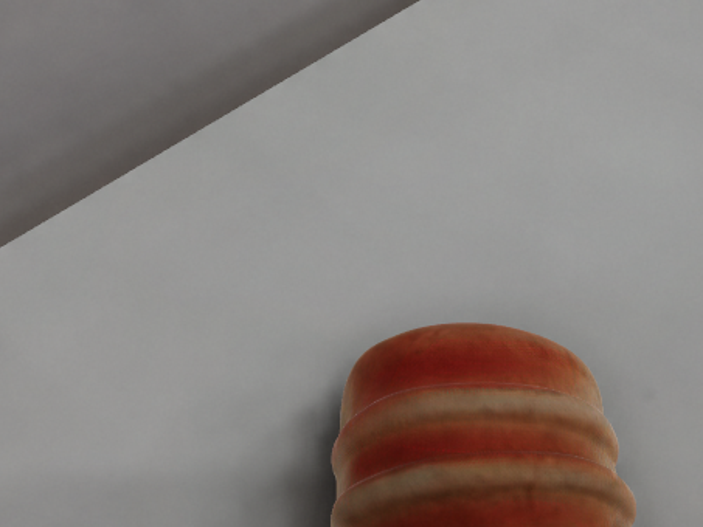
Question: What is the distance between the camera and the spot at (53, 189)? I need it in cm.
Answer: 36.6 cm

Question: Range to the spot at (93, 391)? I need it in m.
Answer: 0.304 m

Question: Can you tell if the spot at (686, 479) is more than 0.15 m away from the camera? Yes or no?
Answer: Yes

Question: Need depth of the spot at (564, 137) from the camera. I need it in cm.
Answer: 35.6 cm

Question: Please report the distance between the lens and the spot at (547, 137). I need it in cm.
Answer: 35.6 cm

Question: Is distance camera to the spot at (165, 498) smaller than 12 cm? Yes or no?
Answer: No

